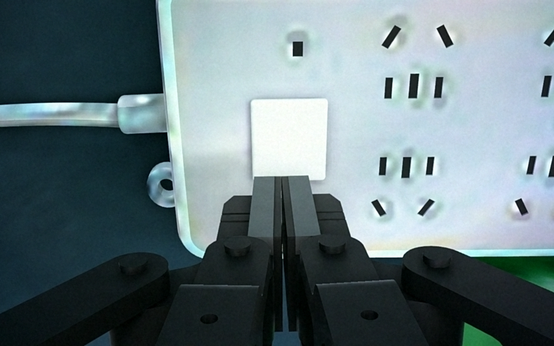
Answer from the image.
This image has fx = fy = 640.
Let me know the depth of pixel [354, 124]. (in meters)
0.19 meters
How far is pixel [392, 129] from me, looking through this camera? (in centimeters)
19 centimeters
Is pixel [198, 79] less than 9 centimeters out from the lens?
nope
